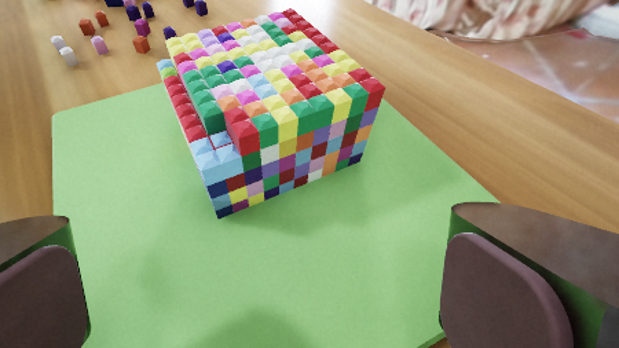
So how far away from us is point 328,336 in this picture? 106 millimeters
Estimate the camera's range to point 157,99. 178 millimeters
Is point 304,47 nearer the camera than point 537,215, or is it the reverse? point 537,215
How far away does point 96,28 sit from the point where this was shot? 239 millimeters
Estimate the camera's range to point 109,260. 112 millimeters
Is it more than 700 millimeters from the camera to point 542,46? yes
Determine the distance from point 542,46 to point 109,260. 1558 millimeters
